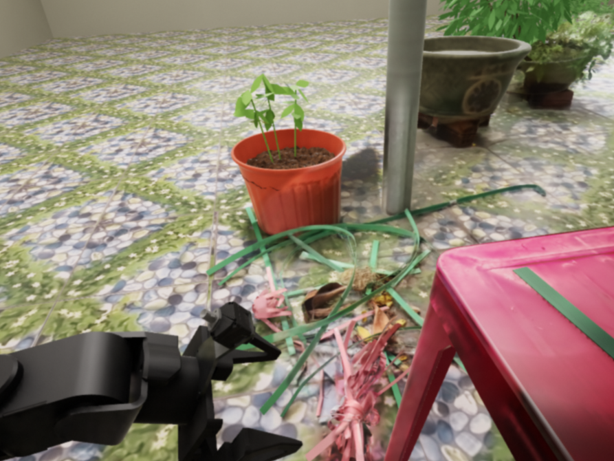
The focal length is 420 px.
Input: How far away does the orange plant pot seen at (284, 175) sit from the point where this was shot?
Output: About 1.176 meters.
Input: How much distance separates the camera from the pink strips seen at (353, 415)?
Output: About 0.693 meters.
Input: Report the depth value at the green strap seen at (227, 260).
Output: About 1.236 meters.
